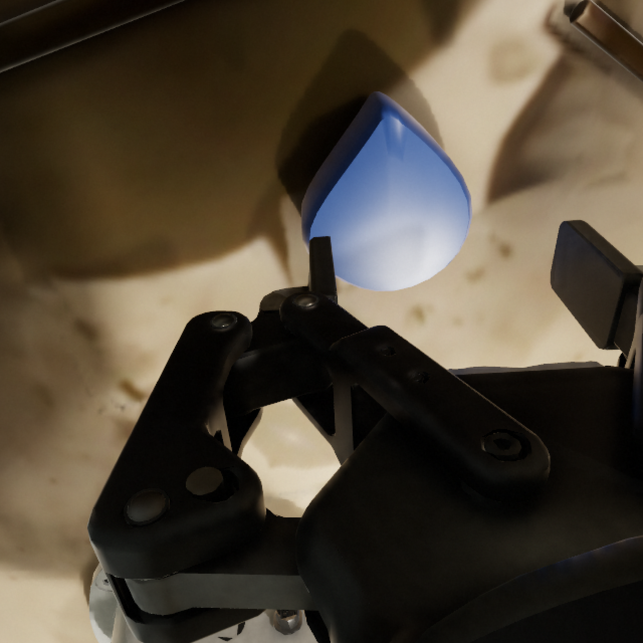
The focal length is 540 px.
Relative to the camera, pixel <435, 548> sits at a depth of 0.069 m.
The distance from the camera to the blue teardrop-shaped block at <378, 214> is 0.199 m.
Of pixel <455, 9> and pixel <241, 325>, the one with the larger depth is pixel <455, 9>.
